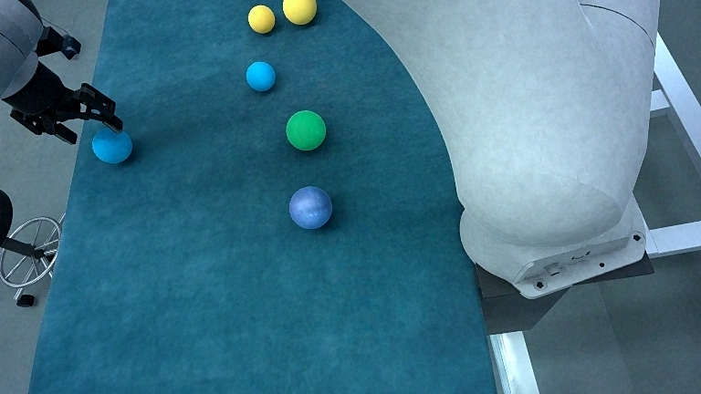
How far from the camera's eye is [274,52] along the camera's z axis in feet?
2.761

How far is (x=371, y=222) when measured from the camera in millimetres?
654

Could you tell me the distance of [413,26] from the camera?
231mm

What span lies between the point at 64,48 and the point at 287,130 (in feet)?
6.544

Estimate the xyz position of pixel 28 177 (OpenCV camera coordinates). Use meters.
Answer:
(-1.369, -0.083, 1.888)

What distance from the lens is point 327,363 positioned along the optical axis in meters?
0.587

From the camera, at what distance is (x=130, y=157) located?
81.9 cm

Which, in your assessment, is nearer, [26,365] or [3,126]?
[26,365]

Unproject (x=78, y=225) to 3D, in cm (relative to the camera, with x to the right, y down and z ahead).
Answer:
(-47.8, 5.1, 78.1)

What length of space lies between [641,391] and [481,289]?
2.708 feet

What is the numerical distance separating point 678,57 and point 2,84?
68.49 inches

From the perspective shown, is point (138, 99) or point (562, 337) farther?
point (562, 337)

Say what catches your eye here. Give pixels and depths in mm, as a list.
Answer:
- small blue ball (265, 73): 768 mm
- small yellow ball (262, 17): 828 mm
- stool (22, 247): 1476 mm
- green ball (299, 134): 683 mm
- large blue ball (105, 149): 768 mm
- purple blue shiny ball (303, 211): 623 mm

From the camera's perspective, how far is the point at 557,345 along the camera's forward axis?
117.2cm

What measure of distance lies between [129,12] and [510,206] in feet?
3.419

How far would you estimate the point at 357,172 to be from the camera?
694 millimetres

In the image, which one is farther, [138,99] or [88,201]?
[138,99]

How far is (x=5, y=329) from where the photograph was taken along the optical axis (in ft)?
5.248
